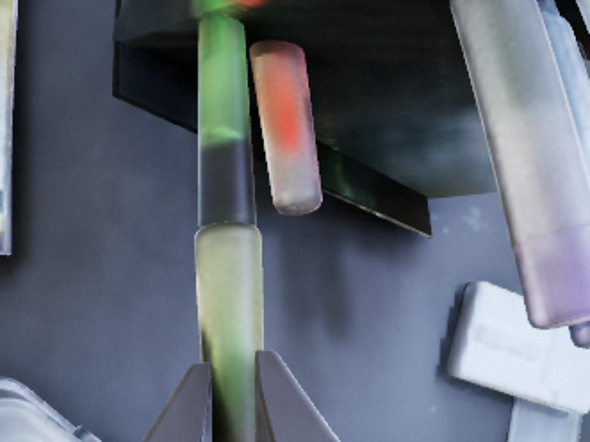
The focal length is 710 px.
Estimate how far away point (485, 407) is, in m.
0.247
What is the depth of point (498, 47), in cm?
9.3
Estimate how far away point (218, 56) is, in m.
0.131
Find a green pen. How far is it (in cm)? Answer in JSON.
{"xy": [234, 293], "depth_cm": 11.2}
